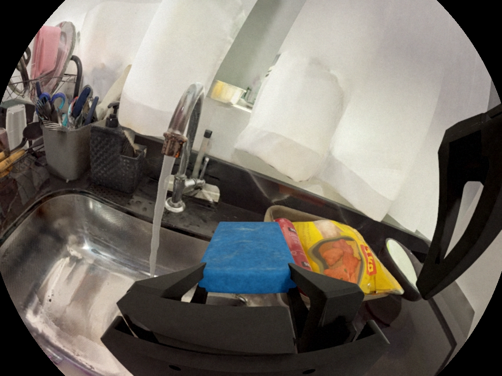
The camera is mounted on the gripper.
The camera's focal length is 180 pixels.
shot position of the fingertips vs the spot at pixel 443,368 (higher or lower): Higher.
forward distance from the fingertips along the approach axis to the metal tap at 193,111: 12 cm.
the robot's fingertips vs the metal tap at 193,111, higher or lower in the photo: Lower.
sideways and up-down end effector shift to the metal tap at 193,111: Left 8 cm, up 15 cm.
